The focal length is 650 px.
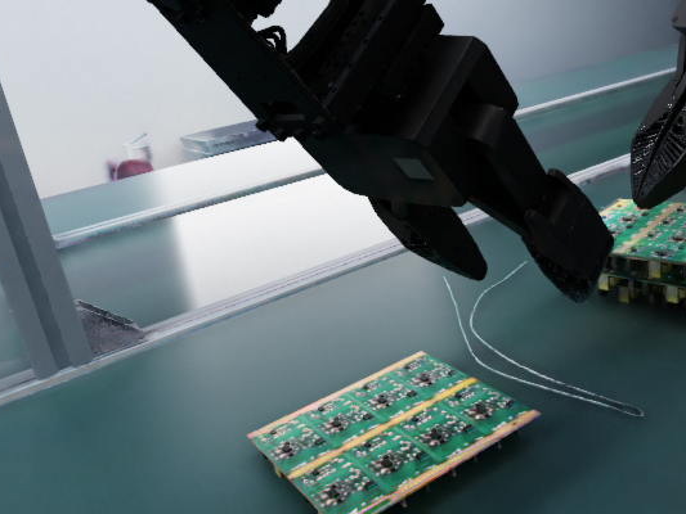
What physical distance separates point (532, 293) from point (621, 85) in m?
1.013

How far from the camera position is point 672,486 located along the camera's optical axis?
0.945 ft

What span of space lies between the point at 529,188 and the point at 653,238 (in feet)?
0.718

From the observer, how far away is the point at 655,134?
46.6 centimetres

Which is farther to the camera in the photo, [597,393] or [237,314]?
[237,314]

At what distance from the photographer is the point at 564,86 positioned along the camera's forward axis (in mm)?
1525

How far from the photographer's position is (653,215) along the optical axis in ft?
1.621

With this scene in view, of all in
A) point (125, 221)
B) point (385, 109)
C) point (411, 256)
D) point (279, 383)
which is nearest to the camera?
point (385, 109)

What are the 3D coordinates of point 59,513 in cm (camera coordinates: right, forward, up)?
(-14.6, 34.1, -13.3)

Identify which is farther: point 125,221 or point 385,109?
point 125,221

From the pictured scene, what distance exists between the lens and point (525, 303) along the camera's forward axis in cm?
48.3

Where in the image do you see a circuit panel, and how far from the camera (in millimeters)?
(657, 239), 447 millimeters

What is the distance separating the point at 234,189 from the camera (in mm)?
961

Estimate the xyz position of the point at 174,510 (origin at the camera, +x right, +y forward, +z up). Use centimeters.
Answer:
(-8.4, 32.8, -12.7)

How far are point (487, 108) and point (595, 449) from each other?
17.8 centimetres

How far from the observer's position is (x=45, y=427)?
426 millimetres

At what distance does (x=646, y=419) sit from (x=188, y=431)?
258mm

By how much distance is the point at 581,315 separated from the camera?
17.80 inches
